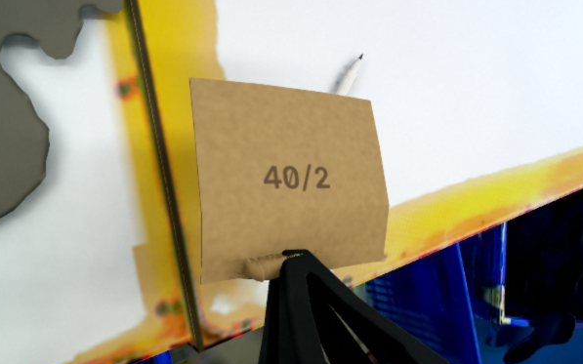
Depth-wise, point [536, 146] exceeds the white marker pen at [344, 90] by 18.7 centimeters.
Depth-wise, point [468, 192] exceeds point [304, 298] by 25.1 centimeters.
Depth-wise, point [516, 220] exceeds point [206, 250] by 123.1 centimeters.
Measured in 3D, the distance from the white marker pen at [344, 90] to the brown paper slip at [290, 156] is 14.2 centimeters.
The z-distance from the camera to point [0, 330] is 18.7 centimeters.
Going straight from point [0, 330] to point [468, 192] covers 39.7 centimeters.
